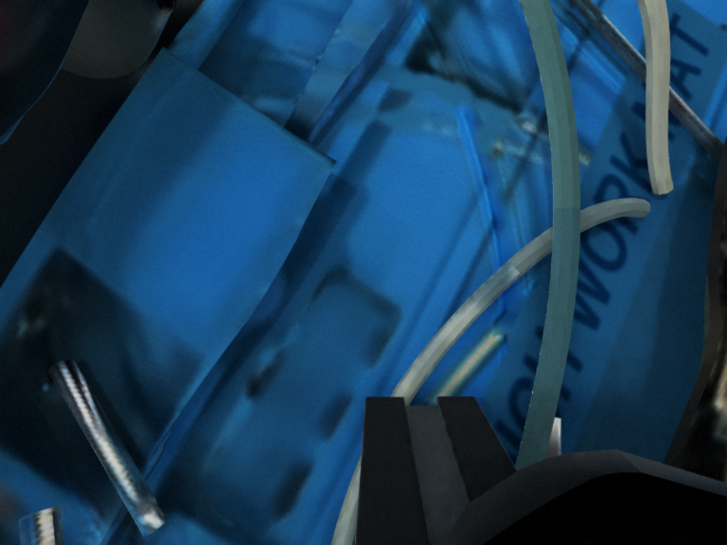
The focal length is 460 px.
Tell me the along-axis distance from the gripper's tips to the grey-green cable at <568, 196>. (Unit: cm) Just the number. 1.7
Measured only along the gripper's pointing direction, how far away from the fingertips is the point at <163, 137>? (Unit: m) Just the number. 0.028
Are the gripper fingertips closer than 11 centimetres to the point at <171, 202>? Yes
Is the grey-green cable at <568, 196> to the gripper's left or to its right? right
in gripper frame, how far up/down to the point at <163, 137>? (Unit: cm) up by 5.9
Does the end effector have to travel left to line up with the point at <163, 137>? Yes
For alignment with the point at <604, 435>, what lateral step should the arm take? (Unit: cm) right by 4.0
